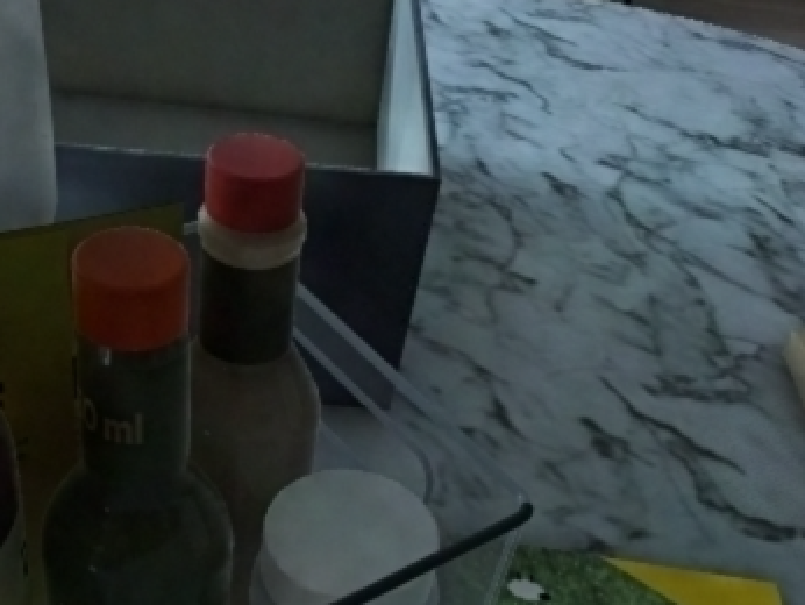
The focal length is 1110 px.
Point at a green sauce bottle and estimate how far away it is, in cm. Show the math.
Position in the image: (112, 527)
Opposite edges: (39, 532), (232, 528)
Size in the image = √((232 − 39)² + (532 − 528)²) = 193 px
Actual size ≈ 4.7 cm
Distance = focal length × actual size ÷ size in the image = 1110 × 4.7 ÷ 193 = 27.0 cm
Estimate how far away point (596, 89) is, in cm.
75.8
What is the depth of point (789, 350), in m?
0.542
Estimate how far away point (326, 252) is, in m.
0.428
